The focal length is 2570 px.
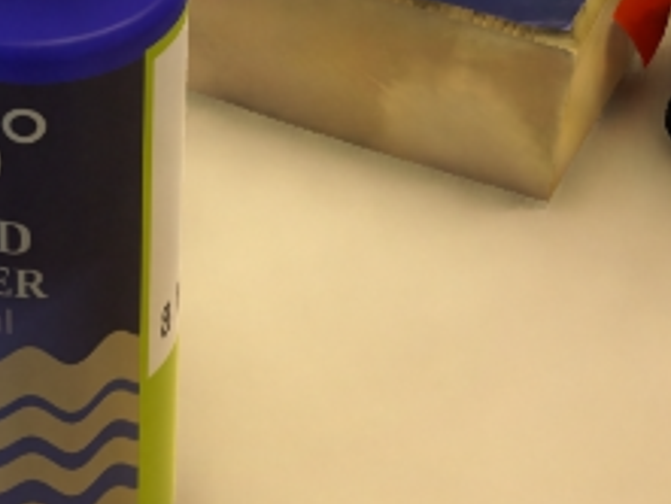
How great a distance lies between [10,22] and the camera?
0.40m

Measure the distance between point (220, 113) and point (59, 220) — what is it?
192 millimetres

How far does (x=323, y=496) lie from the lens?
518 millimetres

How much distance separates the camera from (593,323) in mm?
561

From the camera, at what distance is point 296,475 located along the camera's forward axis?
0.52 m

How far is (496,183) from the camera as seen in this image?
0.59 metres

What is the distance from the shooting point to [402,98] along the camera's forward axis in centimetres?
58.8

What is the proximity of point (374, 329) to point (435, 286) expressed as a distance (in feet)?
0.07

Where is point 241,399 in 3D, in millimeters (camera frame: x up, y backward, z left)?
(-31, -537, 20)

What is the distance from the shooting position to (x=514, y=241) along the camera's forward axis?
0.58 metres

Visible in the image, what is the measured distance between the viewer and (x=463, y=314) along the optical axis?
1.840 ft

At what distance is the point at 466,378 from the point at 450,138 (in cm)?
6.8

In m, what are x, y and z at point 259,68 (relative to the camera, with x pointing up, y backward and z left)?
(0.043, -0.599, 0.018)

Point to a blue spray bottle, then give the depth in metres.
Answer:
(89,10), 0.401 metres
